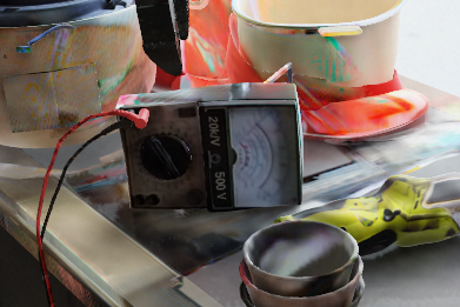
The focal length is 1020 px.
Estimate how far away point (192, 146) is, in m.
0.944
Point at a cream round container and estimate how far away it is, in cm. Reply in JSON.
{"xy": [275, 32], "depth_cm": 105.6}
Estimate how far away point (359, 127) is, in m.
1.059
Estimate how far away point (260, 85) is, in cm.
94.1
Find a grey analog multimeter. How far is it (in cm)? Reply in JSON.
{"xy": [248, 168], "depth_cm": 94.1}
